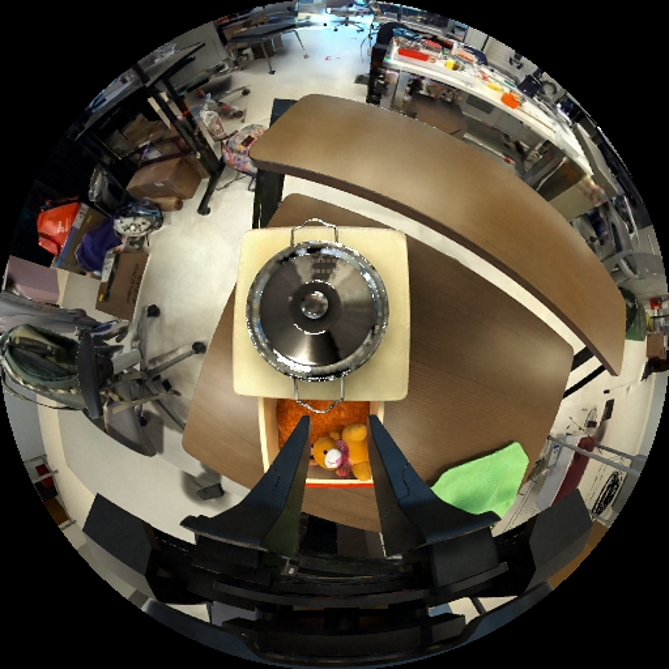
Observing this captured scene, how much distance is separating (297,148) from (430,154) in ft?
0.448

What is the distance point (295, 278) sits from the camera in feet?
0.514

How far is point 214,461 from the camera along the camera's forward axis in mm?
290

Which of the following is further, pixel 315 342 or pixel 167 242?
pixel 167 242

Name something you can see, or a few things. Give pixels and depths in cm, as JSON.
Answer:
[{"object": "dark rucksack", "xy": [73, 349], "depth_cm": 38.4}, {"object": "metal pot lid", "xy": [322, 285], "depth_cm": 15.5}]

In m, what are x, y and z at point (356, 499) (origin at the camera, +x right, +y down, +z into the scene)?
(0.033, 0.250, 0.288)

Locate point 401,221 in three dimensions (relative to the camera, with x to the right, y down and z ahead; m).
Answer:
(0.336, -0.564, 1.032)

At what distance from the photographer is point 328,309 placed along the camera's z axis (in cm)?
15.4

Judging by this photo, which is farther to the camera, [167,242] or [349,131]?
[167,242]

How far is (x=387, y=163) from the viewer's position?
0.174m

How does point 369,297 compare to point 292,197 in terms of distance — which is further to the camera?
point 292,197

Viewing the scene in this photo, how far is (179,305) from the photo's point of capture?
102.5 cm

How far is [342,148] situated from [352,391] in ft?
0.745

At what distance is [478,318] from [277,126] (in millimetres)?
365

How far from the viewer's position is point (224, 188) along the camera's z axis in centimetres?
105.4

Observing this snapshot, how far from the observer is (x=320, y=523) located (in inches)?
34.10

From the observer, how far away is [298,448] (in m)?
0.090

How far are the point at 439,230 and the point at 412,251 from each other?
12.2 cm
